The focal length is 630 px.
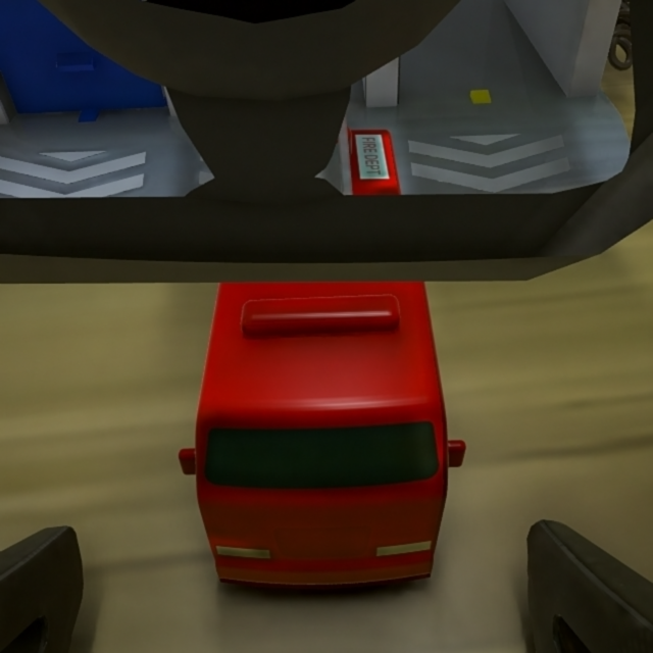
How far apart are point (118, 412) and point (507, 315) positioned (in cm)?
10.3

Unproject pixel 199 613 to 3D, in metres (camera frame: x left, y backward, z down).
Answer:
(0.023, -0.117, 0.053)

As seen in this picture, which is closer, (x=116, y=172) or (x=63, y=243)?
(x=63, y=243)

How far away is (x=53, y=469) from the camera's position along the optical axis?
0.141 metres

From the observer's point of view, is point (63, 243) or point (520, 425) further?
point (520, 425)

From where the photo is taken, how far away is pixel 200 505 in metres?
0.101

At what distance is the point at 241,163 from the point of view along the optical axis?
2.3cm

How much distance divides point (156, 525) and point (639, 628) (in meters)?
0.092

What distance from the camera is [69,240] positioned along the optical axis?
2.4 centimetres

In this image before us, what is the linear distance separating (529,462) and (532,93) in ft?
0.473

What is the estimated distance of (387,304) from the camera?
10.4cm

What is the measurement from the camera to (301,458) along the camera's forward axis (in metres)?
0.096

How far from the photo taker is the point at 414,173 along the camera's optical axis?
0.201m

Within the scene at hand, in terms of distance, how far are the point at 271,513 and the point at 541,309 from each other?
103 mm

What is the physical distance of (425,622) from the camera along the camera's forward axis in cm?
11.4

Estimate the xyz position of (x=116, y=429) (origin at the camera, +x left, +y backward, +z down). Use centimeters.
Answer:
(4.9, -14.9, 2.4)

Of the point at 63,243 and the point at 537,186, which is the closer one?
the point at 63,243
